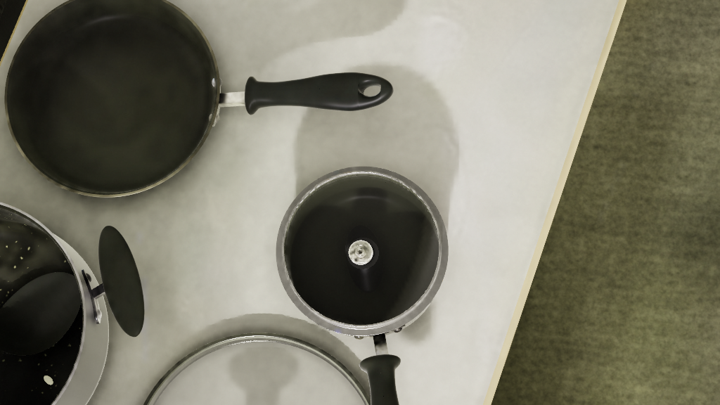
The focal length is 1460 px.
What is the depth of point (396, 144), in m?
1.383
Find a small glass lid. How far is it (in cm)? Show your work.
Position in the image: (394, 257)
Edge pixels: (275, 251), (448, 251)
Size in pixels = 448 − 275 = 173 px
Real size ≈ 15.3 cm
Depth = focal length × real size / size in pixels = 1460 × 15.3 / 173 = 129.1 cm
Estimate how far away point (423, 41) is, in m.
1.404
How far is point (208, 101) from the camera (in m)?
1.395
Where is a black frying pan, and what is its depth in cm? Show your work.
Position in the image: (92, 133)
Edge pixels: (4, 98), (388, 98)
Size in pixels = 388 − 4 = 384 px
Real size ≈ 37.2 cm
Depth = focal length × real size / size in pixels = 1460 × 37.2 / 384 = 141.4 cm
